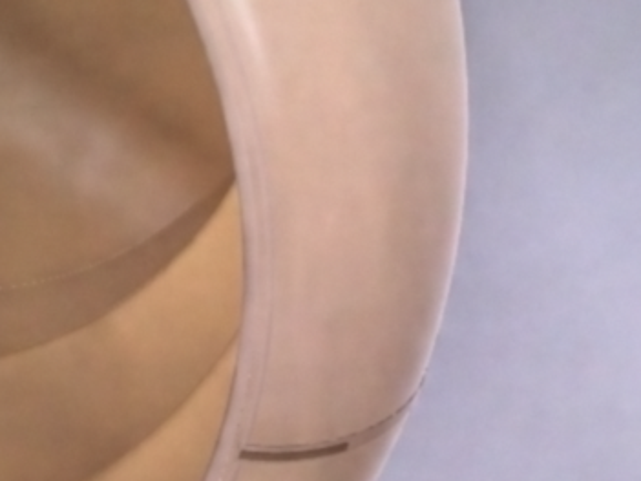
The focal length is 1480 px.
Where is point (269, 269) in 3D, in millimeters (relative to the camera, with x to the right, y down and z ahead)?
(-3, 2, 76)

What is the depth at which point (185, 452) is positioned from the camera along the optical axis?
116mm

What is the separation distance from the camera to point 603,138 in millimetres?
176

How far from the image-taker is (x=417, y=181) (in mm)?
81

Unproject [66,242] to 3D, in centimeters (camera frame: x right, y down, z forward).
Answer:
(-3.1, 0.0, 17.8)

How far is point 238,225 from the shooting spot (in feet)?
0.47

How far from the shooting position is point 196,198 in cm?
17.6

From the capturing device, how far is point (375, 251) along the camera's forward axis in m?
0.08

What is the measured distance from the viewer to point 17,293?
180mm

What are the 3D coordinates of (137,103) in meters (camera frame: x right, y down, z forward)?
(-0.021, -0.016, 0.172)

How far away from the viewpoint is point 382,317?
0.08 m

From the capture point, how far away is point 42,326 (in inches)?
7.01
